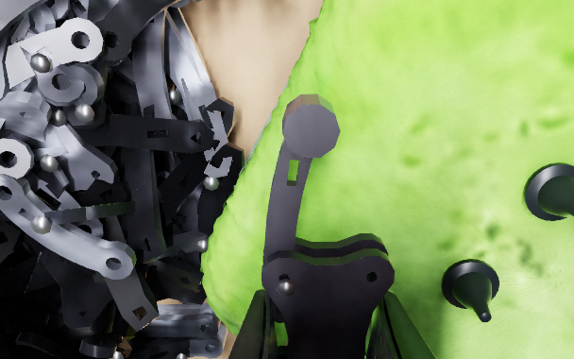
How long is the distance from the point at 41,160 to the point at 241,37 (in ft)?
0.215

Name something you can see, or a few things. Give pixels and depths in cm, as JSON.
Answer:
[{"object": "black funnel-shaped cone", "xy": [565, 183], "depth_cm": 11.6}, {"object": "dark grey linkage", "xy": [355, 269], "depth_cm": 10.1}]

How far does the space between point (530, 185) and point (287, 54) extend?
77mm

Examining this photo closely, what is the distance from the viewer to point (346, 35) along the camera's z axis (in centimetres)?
11.2

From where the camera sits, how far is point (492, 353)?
14.5 cm

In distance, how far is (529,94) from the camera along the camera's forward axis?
0.114 m

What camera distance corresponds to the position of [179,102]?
0.461ft

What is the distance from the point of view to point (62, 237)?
0.115 meters

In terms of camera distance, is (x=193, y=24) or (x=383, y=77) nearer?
(x=383, y=77)

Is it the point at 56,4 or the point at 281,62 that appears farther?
the point at 281,62

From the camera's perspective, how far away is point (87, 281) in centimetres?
13.5

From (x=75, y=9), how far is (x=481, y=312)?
127 millimetres

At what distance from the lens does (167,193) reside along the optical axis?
5.29 inches

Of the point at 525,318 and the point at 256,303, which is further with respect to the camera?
the point at 525,318

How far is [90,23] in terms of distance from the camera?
107 mm

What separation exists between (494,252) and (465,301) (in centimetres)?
1.6

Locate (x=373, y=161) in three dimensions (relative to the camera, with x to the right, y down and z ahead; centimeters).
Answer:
(2.2, -0.5, 12.3)

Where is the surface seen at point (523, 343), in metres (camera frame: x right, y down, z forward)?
(0.072, 0.050, 0.143)
